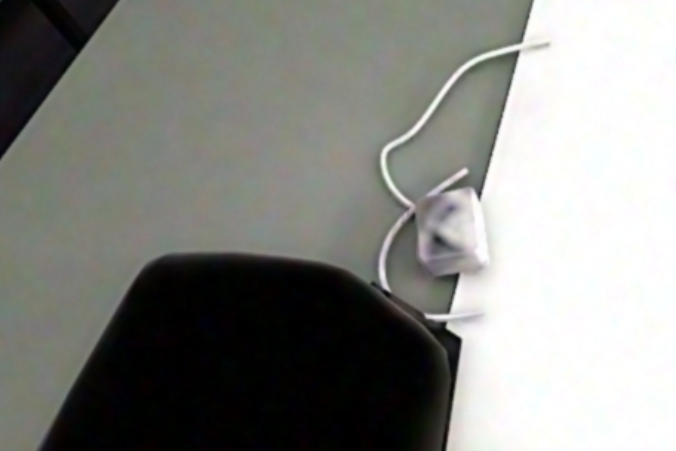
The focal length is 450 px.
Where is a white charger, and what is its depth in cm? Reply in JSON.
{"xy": [442, 217], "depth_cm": 29.4}
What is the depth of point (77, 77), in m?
0.580
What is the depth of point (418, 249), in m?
0.291
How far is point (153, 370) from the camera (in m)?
0.224
